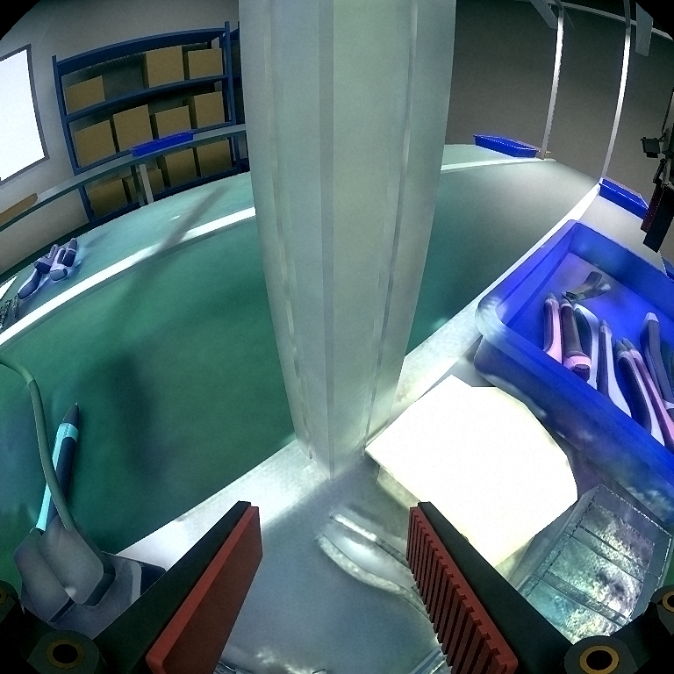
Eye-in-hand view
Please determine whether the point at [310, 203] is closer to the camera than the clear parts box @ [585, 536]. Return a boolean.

true

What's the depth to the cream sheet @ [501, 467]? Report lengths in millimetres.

171 millimetres from the camera.

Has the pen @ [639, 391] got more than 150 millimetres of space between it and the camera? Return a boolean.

true

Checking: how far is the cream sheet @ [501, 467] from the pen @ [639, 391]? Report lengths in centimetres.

About 20.2 centimetres, straight-line.

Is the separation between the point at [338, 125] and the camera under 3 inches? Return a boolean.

true

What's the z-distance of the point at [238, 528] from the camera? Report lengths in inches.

The camera is 2.9 inches from the point at [238, 528].

